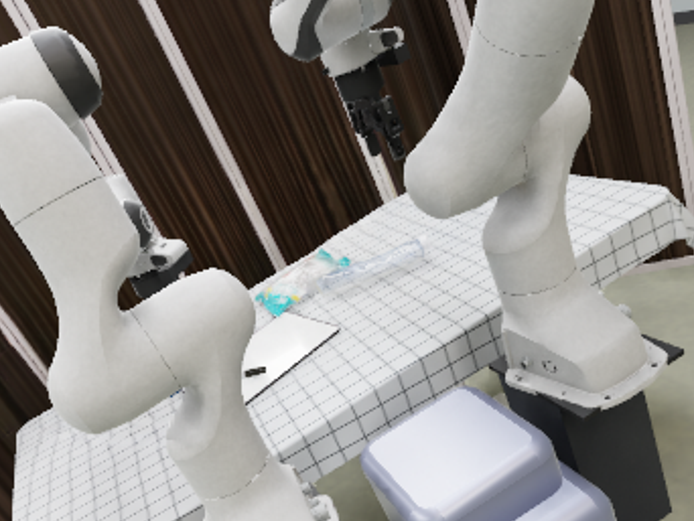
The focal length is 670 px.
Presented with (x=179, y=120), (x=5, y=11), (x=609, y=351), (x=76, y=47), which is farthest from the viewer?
(x=179, y=120)

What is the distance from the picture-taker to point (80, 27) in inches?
65.17

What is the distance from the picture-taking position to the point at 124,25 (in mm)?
1831

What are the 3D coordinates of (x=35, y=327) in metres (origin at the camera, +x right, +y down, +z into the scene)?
(-0.812, 0.174, 1.669)

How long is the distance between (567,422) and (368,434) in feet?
1.074

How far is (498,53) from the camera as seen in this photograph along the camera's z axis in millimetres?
712

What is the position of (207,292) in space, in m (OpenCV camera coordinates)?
(-0.156, 0.038, 0.739)

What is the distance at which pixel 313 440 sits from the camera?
1084mm

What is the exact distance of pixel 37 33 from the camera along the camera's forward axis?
743 mm

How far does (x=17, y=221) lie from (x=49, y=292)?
3.539ft

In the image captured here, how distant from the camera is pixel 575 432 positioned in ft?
3.188

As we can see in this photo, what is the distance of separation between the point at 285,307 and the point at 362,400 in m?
0.468

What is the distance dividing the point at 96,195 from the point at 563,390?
0.652 meters

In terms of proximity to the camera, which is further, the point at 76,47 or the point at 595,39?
the point at 595,39

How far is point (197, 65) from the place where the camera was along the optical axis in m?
1.993

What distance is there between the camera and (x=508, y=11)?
0.673 m

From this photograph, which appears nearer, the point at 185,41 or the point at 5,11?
the point at 5,11
